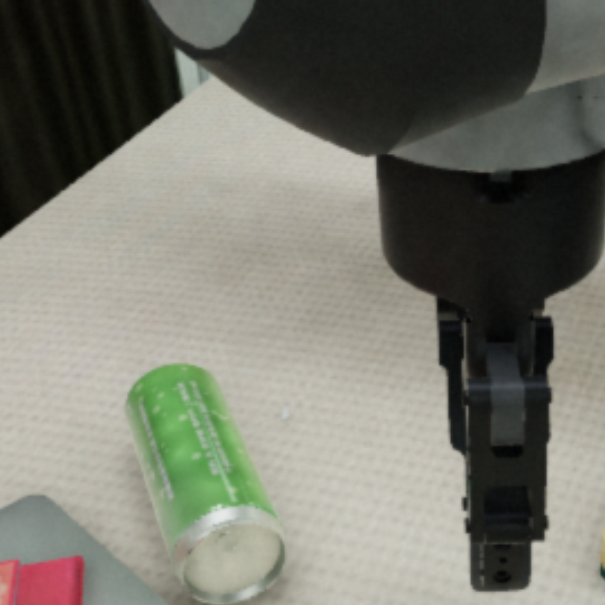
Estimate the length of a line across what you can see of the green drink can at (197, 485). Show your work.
Real size: about 5.4 cm
Endpoints: (152, 505), (253, 461)
Size in pixels = sqrt((253 - 152)^2 + (505 - 461)^2) = 110 px
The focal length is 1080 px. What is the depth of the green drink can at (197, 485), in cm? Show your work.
Depth = focal length * real size / size in pixels = 1080 * 5.4 / 110 = 53.0 cm
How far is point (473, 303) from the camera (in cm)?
33.4
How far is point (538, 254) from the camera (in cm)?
32.6
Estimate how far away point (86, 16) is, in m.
1.147
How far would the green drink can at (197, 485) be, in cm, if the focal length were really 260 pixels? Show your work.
Depth = focal length * real size / size in pixels = 260 * 5.4 / 110 = 12.8 cm
